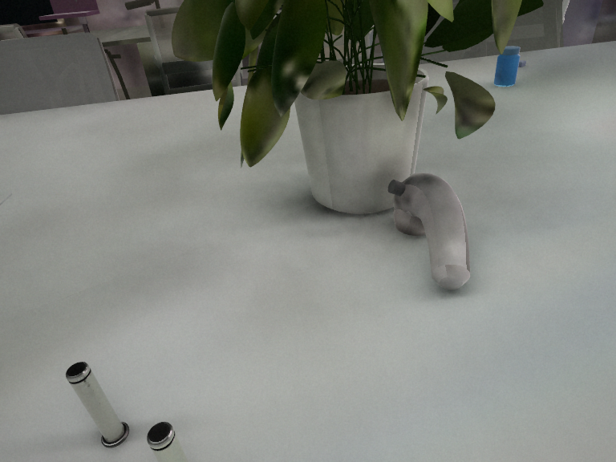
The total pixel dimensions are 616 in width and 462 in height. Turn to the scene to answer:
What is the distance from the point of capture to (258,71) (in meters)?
0.36

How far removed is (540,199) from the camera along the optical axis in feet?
1.34

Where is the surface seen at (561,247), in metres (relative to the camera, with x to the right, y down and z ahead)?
(0.214, 0.014, 0.340)

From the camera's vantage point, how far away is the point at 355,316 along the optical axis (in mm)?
294

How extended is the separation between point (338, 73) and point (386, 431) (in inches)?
10.33

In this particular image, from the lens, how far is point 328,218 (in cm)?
41.5

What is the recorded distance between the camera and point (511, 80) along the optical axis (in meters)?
0.76

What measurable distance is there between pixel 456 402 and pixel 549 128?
49.1 centimetres

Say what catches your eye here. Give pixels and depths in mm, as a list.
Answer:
- pin [160, 435]: 166 mm
- potted green plant [371, 104]: 341 mm
- curved gray handle [429, 205]: 327 mm
- small blue jar [508, 79]: 763 mm

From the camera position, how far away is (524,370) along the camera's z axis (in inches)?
9.54

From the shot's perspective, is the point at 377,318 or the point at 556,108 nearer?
the point at 377,318

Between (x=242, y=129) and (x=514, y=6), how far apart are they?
0.787 ft

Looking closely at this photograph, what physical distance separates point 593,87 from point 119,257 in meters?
0.81

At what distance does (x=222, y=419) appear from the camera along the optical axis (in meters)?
0.23

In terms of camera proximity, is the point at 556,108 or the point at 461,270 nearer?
the point at 461,270

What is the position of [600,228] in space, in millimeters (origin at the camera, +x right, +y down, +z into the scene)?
(260, -2, 358)

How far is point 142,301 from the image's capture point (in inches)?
13.00

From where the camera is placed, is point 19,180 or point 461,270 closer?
point 461,270
